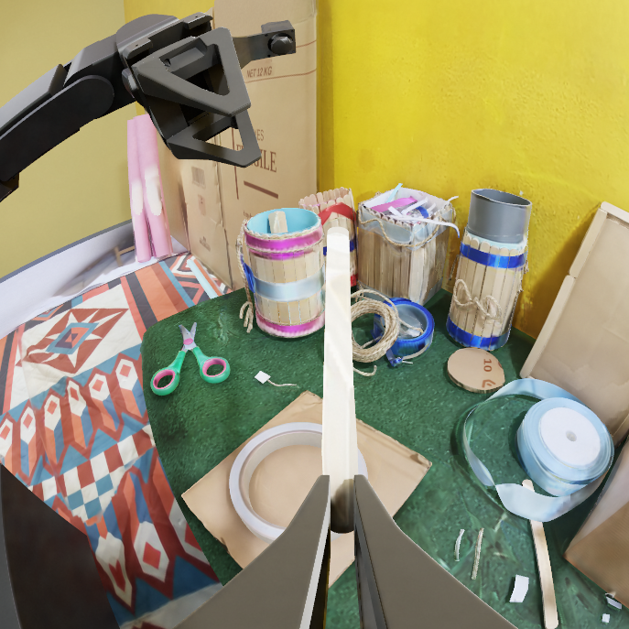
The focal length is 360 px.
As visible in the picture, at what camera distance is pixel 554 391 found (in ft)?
0.89

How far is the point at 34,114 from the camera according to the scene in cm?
20.8

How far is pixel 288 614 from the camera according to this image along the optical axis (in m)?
0.04

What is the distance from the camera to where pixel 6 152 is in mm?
221

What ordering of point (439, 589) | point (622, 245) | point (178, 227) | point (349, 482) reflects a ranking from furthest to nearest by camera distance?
point (178, 227), point (622, 245), point (349, 482), point (439, 589)

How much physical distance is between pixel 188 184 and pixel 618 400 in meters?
1.25

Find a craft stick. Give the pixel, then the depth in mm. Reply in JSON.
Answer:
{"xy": [337, 393], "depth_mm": 116}

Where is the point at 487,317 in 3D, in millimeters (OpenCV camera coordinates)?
(172, 1, 325)

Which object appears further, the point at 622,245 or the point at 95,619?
the point at 95,619

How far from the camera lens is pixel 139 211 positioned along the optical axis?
1.21 metres

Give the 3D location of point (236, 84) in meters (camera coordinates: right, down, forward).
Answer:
(-0.046, -0.133, 0.174)

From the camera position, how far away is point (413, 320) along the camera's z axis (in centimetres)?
38.1

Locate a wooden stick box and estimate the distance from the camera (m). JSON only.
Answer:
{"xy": [414, 262], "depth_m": 0.360}

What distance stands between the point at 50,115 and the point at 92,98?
42mm

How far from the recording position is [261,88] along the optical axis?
556 millimetres

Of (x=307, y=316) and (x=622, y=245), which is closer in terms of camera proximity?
(x=622, y=245)

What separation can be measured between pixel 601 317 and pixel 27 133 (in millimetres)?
541

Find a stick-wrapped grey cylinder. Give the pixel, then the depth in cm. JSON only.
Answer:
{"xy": [491, 234], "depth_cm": 29.2}

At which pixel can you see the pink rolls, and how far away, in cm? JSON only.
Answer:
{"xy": [151, 201], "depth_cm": 120.4}

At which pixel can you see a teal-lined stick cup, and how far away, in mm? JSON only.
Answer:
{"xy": [298, 282], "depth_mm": 345}

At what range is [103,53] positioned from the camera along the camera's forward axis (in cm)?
20.8

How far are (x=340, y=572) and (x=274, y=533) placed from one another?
0.164 feet
